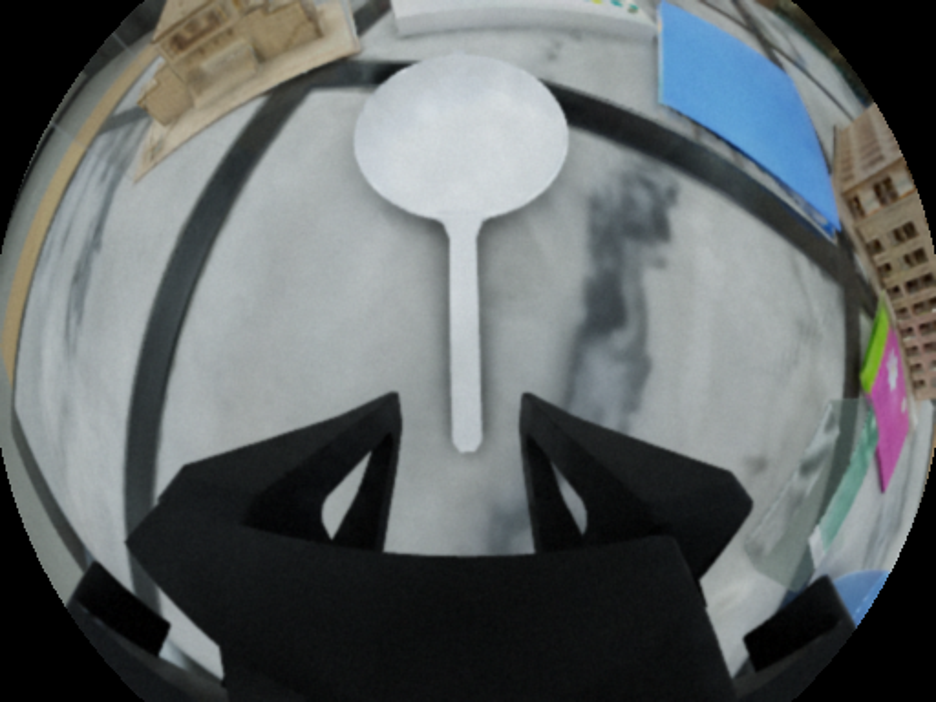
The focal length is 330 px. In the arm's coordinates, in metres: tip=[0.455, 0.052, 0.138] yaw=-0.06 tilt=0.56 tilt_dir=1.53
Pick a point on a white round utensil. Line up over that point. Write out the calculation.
White round utensil: at (470, 158)
Where the gripper would land: (463, 404)
Offset right in the image: about 0.004 m
Offset up in the image: about 0.140 m
Image right, in the arm's axes = (cos(yaw), sin(yaw)) = (cos(-0.06), sin(-0.06)) = (0.998, -0.060)
Image up, in the arm's axes = (-sin(yaw), cos(yaw)) = (0.060, 0.998)
Move = offset right * image right + offset up * image up = 0.004 * (0.998, -0.060) + 0.140 * (0.060, 0.998) = (0.012, 0.139) m
Goal = tip + move = (0.455, 0.052) + (0.012, 0.139) = (0.467, 0.191) m
Distance to move = sqrt(0.012^2 + 0.139^2) = 0.140 m
Lined up before the move (within 0.02 m)? 0.140 >= 0.02, so no
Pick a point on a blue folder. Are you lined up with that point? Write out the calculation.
Blue folder: at (693, 53)
Where the gripper would land: (463, 404)
Offset right in the image: about 0.237 m
Offset up in the image: about 0.337 m
Image right, in the arm's axes = (cos(yaw), sin(yaw)) = (cos(-0.06), sin(-0.06)) = (0.998, -0.060)
Image up, in the arm's axes = (-sin(yaw), cos(yaw)) = (0.060, 0.998)
Move = offset right * image right + offset up * image up = 0.237 * (0.998, -0.060) + 0.337 * (0.060, 0.998) = (0.257, 0.322) m
Goal = tip + move = (0.455, 0.052) + (0.257, 0.322) = (0.712, 0.374) m
Distance to move = sqrt(0.257^2 + 0.322^2) = 0.412 m
Lined up (within 0.02 m)? 0.412 >= 0.02, so no
